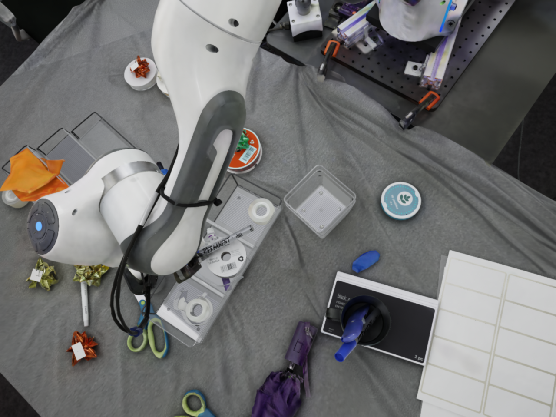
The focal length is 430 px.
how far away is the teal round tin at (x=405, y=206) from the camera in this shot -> 84.6 centimeters
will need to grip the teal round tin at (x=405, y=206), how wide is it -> 7.7 centimeters
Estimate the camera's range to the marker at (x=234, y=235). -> 83.3 centimeters
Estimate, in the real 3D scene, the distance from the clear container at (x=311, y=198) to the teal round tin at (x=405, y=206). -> 18.7 centimeters
